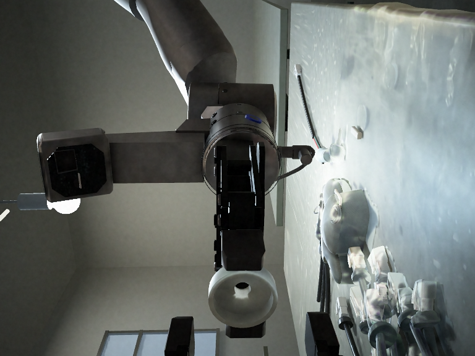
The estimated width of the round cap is 2.9 cm.
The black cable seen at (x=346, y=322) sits 65.1 cm from the camera.
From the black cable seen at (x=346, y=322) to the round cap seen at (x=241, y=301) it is 50.1 cm.
